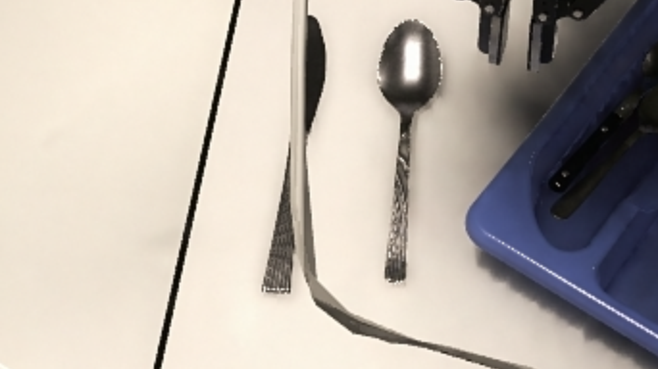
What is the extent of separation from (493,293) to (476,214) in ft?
0.182

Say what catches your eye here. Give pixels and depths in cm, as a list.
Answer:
- silver spoon (420, 54): 87.8 cm
- teaspoon (651, 110): 85.0 cm

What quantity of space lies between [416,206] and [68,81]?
0.245m

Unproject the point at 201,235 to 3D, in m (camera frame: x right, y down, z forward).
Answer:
(-0.077, 0.031, 0.827)

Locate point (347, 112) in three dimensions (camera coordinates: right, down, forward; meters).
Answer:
(0.012, -0.046, 0.868)

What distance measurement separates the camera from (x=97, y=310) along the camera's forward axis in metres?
0.802

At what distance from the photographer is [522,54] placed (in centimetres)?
88.5

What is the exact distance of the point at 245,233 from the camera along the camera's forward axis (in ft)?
2.708

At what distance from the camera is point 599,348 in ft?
2.528

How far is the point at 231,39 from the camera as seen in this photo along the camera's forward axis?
36.40 inches

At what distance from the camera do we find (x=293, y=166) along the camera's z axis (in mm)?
375

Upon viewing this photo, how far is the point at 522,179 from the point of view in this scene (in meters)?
0.777

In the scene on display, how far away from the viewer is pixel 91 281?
0.813 m
